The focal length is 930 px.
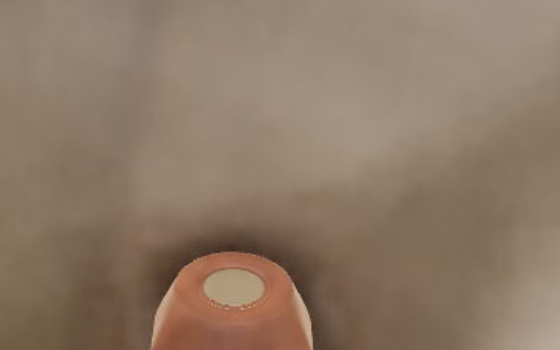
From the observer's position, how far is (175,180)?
0.100 meters

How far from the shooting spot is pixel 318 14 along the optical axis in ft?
0.298

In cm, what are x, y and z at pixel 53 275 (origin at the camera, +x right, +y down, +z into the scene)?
(-2.6, 1.2, 10.6)

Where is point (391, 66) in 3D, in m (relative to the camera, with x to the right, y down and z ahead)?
(0.011, -0.011, 0.094)

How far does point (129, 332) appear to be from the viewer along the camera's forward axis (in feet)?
0.363

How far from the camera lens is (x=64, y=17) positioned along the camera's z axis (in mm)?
90

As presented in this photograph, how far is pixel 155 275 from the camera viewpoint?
0.106 meters

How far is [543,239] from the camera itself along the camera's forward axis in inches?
4.14

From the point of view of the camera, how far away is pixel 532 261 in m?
0.107

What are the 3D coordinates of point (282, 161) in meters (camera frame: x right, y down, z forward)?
(0.000, -0.001, 0.099)

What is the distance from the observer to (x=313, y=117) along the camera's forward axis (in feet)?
0.317

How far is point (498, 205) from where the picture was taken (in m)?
0.103

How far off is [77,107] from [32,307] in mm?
28
